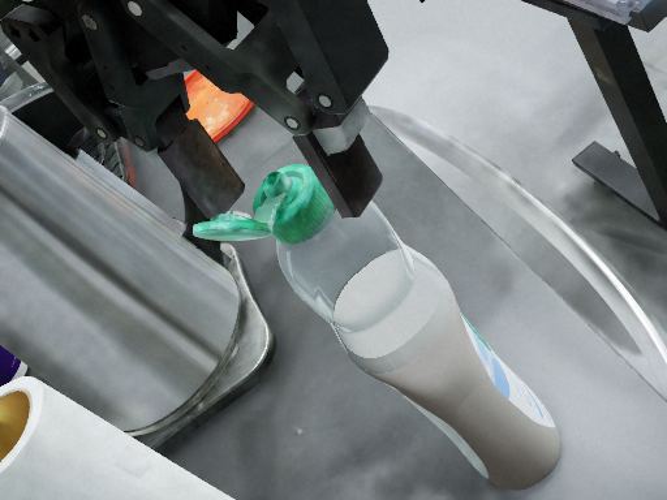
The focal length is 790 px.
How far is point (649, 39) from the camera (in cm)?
181.4
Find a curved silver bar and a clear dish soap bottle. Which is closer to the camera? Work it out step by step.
Curved silver bar: at (446, 150), depth ~ 74.8 cm
Clear dish soap bottle: at (336, 280), depth ~ 30.6 cm
Depths: 30.6 < 74.8
Answer: clear dish soap bottle
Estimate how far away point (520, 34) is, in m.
2.09
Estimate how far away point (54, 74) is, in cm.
29.5
